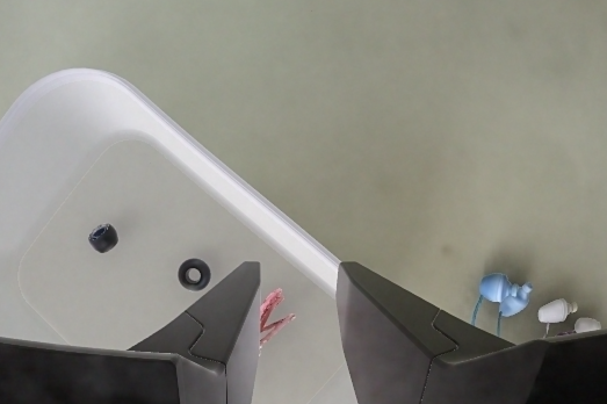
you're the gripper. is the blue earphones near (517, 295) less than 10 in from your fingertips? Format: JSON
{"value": true}
